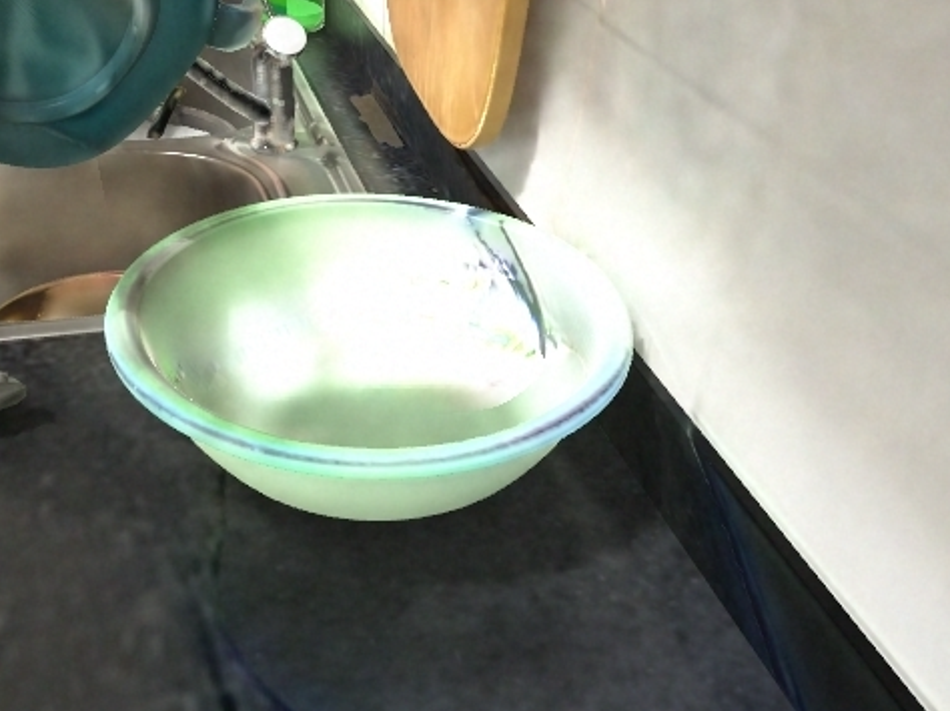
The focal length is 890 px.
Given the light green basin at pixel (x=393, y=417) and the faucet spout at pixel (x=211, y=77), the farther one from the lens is the faucet spout.
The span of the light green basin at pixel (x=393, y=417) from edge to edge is 0.258 meters.
